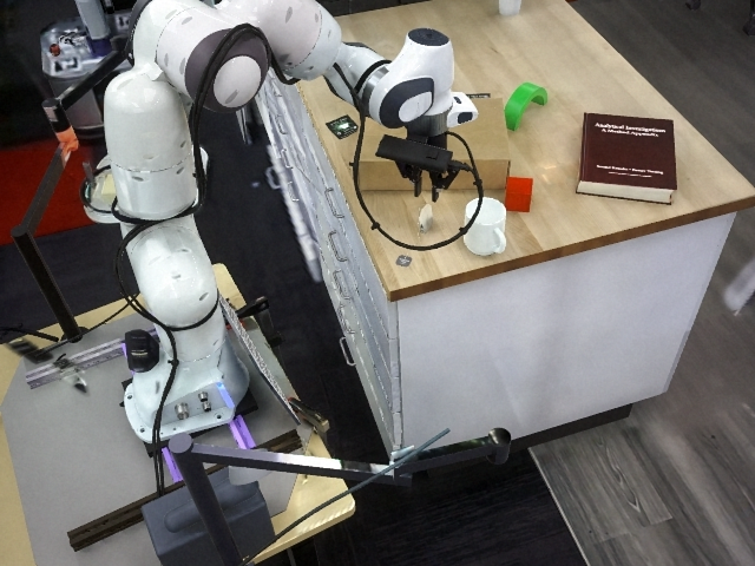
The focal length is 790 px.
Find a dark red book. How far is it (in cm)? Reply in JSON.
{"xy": [624, 142], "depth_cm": 171.9}
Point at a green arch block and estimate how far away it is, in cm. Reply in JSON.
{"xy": [530, 92], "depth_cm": 180.5}
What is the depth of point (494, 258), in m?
1.55
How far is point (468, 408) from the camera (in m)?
1.95
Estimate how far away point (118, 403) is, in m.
1.46
